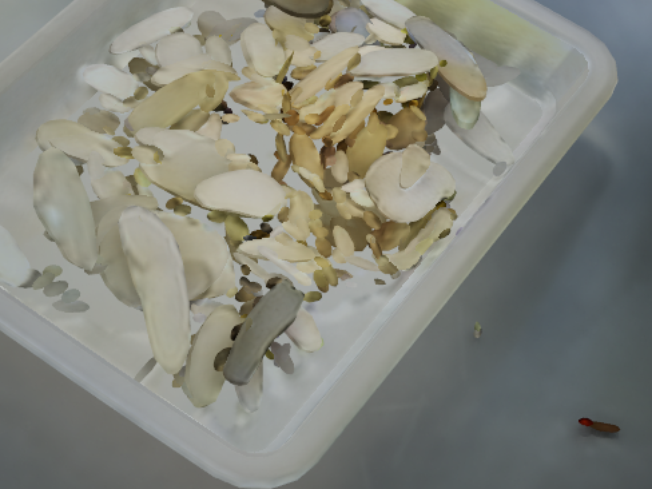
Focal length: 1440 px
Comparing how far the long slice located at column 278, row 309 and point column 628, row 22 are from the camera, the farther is point column 628, row 22.
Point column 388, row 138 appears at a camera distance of fifty-nine centimetres.
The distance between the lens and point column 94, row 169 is fifty-eight centimetres.
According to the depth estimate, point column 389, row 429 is fifty-four centimetres from the camera.
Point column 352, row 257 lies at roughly fifty-seven centimetres from the camera.
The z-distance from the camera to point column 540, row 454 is fifty-four centimetres.
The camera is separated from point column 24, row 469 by fifty-two centimetres.
